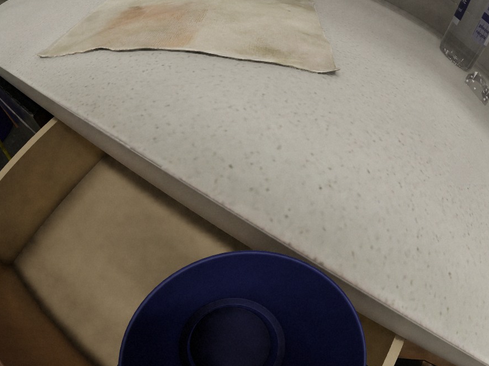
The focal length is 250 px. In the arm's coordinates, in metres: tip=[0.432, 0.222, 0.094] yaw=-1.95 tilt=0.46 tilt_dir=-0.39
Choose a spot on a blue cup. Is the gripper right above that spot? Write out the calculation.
Blue cup: at (218, 339)
Where the gripper would land: (229, 351)
Error right in the image ≈ -0.006 m
Error up in the image ≈ 0.008 m
Image right, in the arm's axes = (cos(yaw), sin(yaw)) = (cos(-1.95), sin(-1.95)) = (-0.370, -0.929)
Image up, in the arm's axes = (-sin(yaw), cos(yaw)) = (0.929, -0.370)
Move = error right * image right + error up * image up = -0.006 * (-0.370, -0.929) + 0.008 * (0.929, -0.370) = (0.010, 0.003) m
New position = tip + move = (0.432, 0.222) + (0.010, 0.003) = (0.442, 0.225) m
Length of the move = sqrt(0.010^2 + 0.003^2) = 0.010 m
Lined up (within 0.02 m)? 0.010 < 0.02, so yes
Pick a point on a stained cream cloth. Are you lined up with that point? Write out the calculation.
Stained cream cloth: at (288, 29)
Where the gripper would land: (229, 351)
Error right in the image ≈ 0.067 m
Error up in the image ≈ 0.261 m
Image right, in the arm's axes = (cos(yaw), sin(yaw)) = (cos(-1.95), sin(-1.95)) = (-0.370, -0.929)
Image up, in the arm's axes = (-sin(yaw), cos(yaw)) = (0.929, -0.370)
Move = error right * image right + error up * image up = 0.067 * (-0.370, -0.929) + 0.261 * (0.929, -0.370) = (0.218, -0.159) m
New position = tip + move = (0.432, 0.222) + (0.218, -0.159) = (0.650, 0.063) m
Length of the move = sqrt(0.218^2 + (-0.159)^2) = 0.270 m
Lined up (within 0.02 m)? 0.270 >= 0.02, so no
